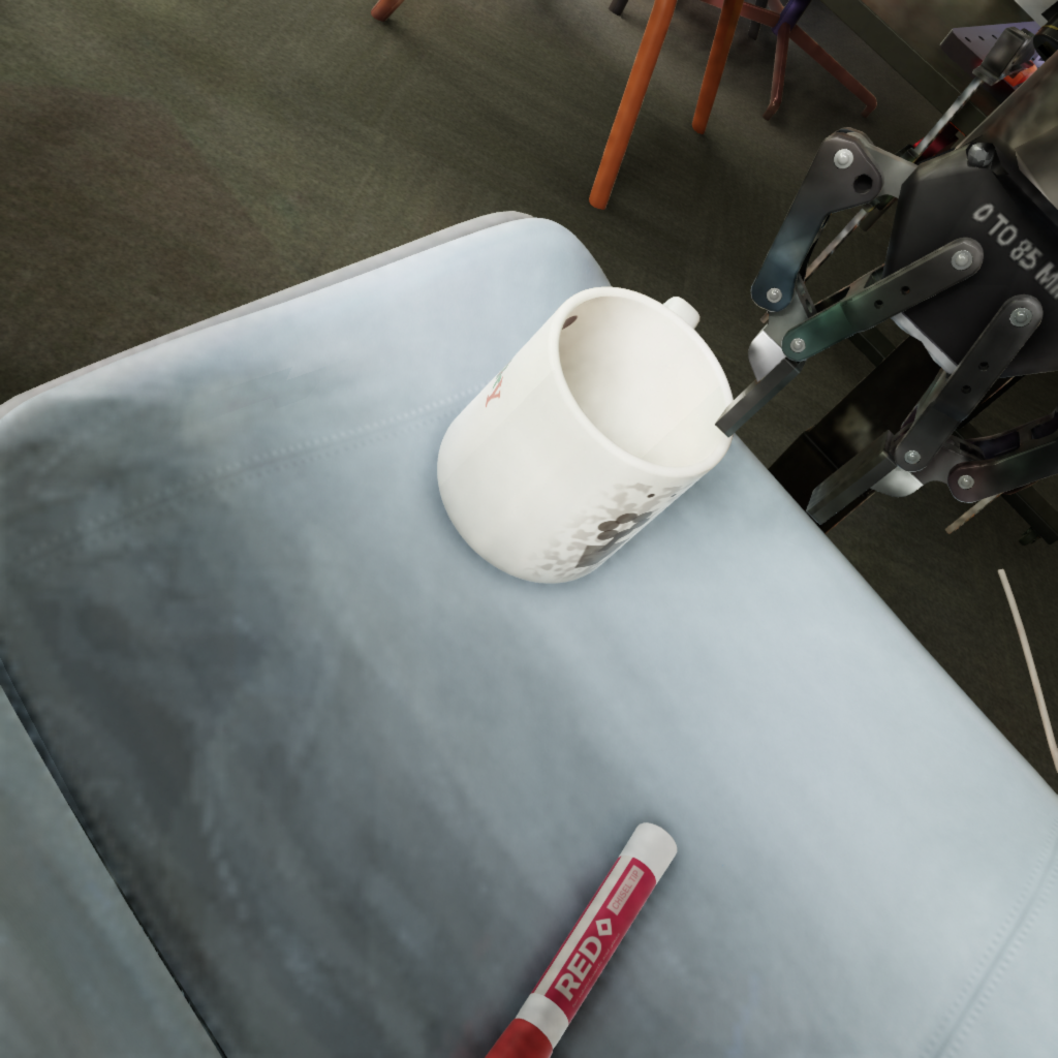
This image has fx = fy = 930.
[request] I want to know how far the white mug at (x=594, y=439) is from the camera. Use cm.
[reply] 34.3
[request] I'd like the real length of the marker at (x=613, y=901), please. Use cm.
[reply] 8.9
[request] the white mug at (x=594, y=439), width
Use cm.
[reply] 8.6
